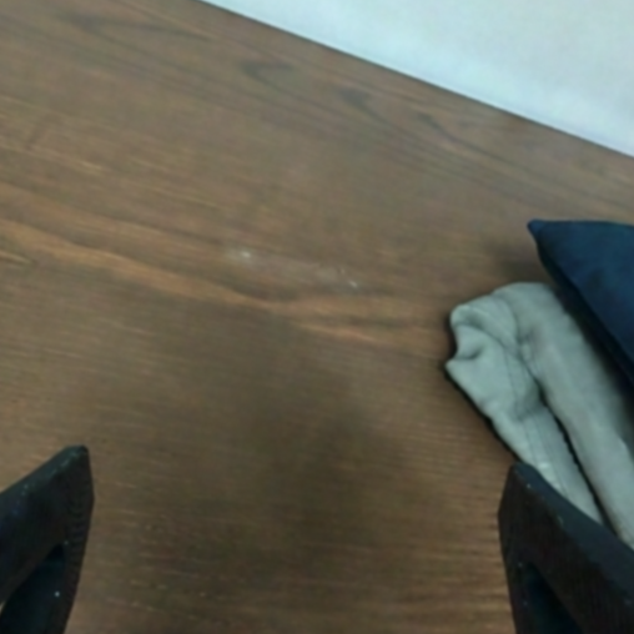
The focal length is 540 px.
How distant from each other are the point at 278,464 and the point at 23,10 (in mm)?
390

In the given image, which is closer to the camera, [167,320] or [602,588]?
[602,588]

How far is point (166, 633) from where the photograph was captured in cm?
20.0

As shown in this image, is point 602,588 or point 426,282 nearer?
point 602,588

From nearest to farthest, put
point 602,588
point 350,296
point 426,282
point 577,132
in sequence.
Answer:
point 602,588, point 350,296, point 426,282, point 577,132

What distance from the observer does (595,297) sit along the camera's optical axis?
0.287 metres

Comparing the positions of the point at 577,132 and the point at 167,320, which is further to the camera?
the point at 577,132

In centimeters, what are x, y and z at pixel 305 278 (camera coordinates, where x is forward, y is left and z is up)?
(33.3, 0.7, 2.3)

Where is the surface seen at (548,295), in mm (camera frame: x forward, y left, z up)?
(329, -139, 13)

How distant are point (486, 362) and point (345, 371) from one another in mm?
80

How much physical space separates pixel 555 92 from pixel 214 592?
0.573 metres

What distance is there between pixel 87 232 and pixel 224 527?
6.91 inches

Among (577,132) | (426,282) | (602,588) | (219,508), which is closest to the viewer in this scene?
(602,588)

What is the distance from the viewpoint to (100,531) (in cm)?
21.2

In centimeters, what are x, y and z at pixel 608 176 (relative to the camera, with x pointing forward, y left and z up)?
(57.4, -30.4, 14.7)

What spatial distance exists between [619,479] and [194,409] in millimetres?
211

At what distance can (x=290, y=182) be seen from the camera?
385 millimetres

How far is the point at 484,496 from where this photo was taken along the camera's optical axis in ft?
0.933

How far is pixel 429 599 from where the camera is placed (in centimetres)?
24.2

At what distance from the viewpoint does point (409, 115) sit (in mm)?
507

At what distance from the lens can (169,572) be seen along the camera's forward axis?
0.212 metres

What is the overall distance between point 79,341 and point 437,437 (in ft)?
0.628

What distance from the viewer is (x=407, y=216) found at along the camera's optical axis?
410 mm
